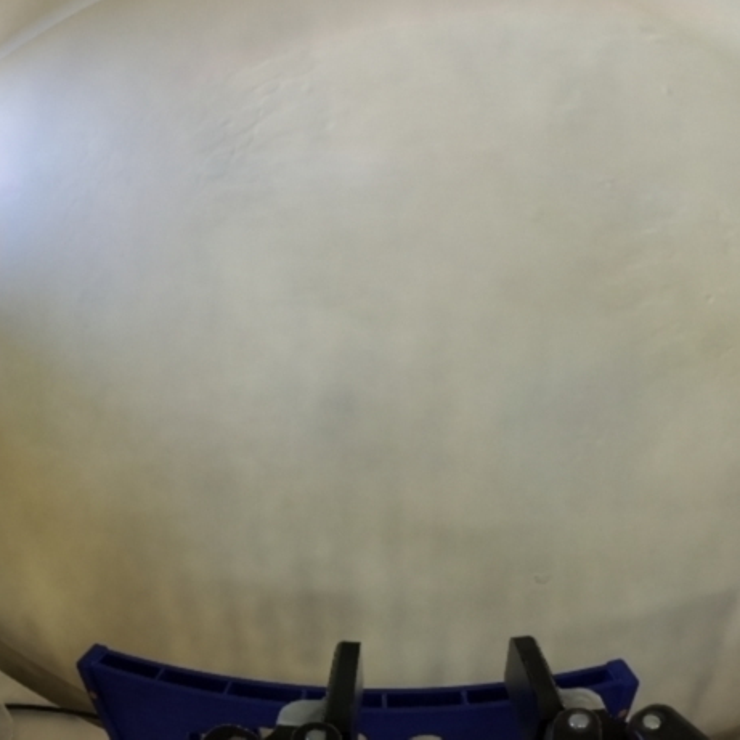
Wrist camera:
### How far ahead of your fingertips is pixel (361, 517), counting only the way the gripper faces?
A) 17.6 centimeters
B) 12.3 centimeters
A) 17.6 centimeters

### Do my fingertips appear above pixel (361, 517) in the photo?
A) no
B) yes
A) no

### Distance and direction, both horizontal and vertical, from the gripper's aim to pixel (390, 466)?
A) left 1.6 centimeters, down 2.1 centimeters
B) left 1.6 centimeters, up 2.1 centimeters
B) left 1.6 centimeters, up 2.1 centimeters

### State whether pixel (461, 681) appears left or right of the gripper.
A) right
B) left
A) right

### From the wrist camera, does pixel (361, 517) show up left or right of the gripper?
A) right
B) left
B) left

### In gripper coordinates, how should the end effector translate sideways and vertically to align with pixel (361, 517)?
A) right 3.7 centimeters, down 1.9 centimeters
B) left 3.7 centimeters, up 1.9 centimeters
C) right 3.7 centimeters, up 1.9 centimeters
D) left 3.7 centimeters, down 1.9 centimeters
D) left 3.7 centimeters, down 1.9 centimeters

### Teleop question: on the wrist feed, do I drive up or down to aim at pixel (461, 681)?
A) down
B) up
A) down

